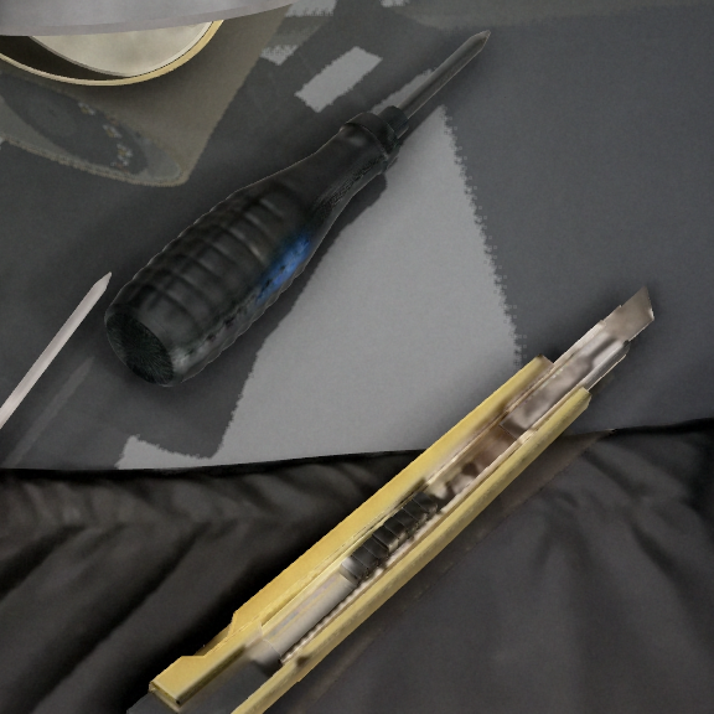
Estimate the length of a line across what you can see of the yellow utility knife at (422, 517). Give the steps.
True span ≈ 1.8 cm
Opposite edges: (390, 479), (446, 545)
Span in the image = sqrt((446 - 390)^2 + (545 - 479)^2) = 87 px
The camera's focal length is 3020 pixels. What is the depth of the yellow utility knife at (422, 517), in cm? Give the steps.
Depth = focal length * true span / span in the image = 3020 * 1.8 / 87 = 62.5 cm
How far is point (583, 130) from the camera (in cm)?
68.7
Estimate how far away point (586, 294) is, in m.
0.668
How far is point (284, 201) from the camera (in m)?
0.644
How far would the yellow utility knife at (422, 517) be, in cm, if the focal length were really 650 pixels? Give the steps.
Depth = focal length * true span / span in the image = 650 * 1.8 / 87 = 13.4 cm
